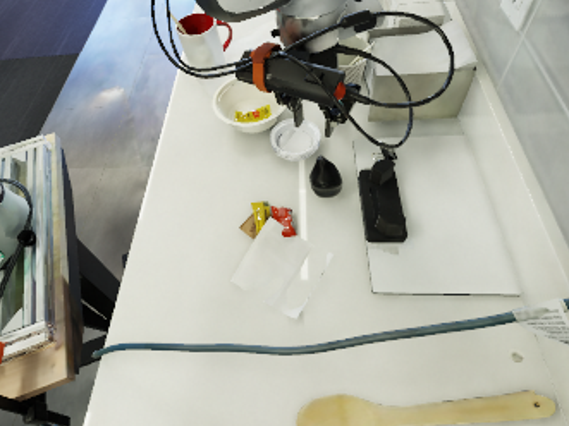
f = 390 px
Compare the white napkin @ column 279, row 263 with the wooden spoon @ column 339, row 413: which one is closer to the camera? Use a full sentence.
Depth-wise, of the white napkin @ column 279, row 263 and the wooden spoon @ column 339, row 413, the nearer is the wooden spoon.
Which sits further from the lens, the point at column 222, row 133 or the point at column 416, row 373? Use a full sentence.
Comparing the point at column 222, row 133 and the point at column 416, row 373, the more distant object is the point at column 222, row 133.
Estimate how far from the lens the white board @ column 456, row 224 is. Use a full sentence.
The scene depth at the white board @ column 456, row 224 is 25.5 in.
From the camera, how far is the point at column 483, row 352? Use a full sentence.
The depth of the point at column 483, row 352 is 21.7 in.
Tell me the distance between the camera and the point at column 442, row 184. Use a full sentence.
The distance between the camera and the point at column 442, row 184 comes out to 27.1 in.
